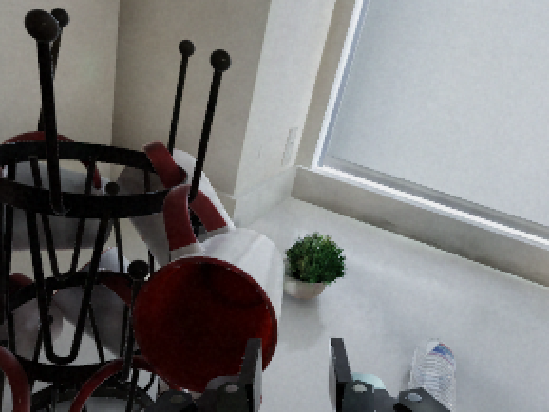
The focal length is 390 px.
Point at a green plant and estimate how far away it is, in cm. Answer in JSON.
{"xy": [308, 270], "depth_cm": 72.4}
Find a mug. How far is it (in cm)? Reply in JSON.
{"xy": [228, 285], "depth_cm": 33.6}
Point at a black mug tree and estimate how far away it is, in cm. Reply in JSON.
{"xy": [113, 207], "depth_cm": 23.1}
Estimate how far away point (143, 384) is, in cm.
50.1
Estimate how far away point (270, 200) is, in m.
1.125
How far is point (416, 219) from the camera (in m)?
1.215
